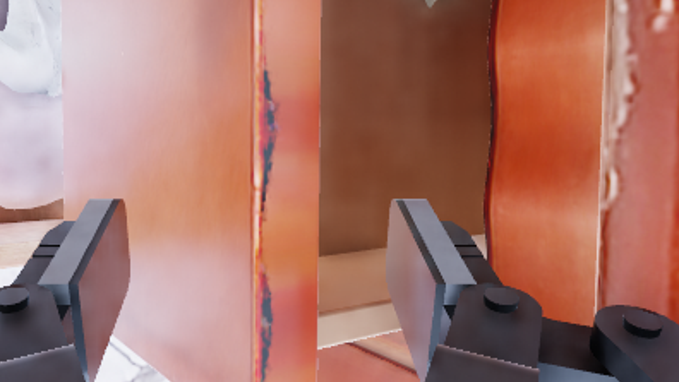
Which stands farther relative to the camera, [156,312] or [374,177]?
[374,177]

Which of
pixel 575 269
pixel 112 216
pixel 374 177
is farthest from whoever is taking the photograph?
pixel 374 177

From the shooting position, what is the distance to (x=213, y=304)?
16.4 cm

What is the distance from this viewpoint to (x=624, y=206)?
13.2 centimetres

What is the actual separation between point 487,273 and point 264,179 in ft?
0.171

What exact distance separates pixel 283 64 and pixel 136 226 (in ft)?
0.275

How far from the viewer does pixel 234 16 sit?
149 mm

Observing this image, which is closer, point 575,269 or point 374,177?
point 575,269

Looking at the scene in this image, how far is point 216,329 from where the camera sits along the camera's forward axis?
0.537ft

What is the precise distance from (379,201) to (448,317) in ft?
0.608

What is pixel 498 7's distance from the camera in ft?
0.614

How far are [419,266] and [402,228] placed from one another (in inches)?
0.58

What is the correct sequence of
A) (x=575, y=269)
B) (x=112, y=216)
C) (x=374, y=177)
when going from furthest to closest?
(x=374, y=177) → (x=575, y=269) → (x=112, y=216)

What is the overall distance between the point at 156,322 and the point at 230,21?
0.093 m

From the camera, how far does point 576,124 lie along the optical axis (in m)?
0.173

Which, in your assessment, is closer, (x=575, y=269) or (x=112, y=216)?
(x=112, y=216)

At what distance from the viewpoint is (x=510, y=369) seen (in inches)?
3.27

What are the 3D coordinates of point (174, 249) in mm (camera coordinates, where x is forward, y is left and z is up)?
(181, 46, -16)

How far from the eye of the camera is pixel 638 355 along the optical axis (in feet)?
0.314

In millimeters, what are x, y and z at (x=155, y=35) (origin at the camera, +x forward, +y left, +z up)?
(183, 53, 45)

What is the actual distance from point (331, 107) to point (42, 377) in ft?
0.684

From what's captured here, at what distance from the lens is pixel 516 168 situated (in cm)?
18.6

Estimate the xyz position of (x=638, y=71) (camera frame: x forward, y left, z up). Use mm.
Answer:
(129, -54, 22)
